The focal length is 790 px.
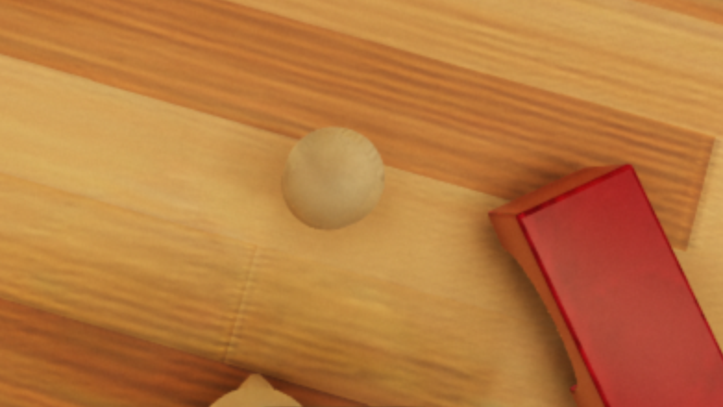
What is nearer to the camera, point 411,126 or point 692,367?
point 692,367

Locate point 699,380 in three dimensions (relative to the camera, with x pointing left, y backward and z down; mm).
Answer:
(-75, -183, 39)

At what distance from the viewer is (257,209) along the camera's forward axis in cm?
20.6

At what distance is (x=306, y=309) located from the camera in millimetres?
206

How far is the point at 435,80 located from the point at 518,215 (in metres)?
0.047

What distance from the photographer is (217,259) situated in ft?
0.672

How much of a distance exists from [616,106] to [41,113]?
152mm

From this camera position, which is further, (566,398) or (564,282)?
(566,398)

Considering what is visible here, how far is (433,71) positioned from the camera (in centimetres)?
20.9

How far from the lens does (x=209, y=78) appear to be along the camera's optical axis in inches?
8.06

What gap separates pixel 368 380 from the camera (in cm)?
20.8

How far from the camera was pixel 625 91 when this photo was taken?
0.212 metres

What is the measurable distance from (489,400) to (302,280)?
5.7 cm

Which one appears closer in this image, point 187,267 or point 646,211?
point 646,211

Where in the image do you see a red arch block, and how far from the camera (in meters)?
[673, 396], 0.183 meters

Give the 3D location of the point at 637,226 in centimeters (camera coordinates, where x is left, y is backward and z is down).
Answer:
(-6.1, -18.3, 0.5)

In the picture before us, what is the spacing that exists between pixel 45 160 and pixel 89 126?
1.5cm

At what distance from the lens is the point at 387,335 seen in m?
0.208
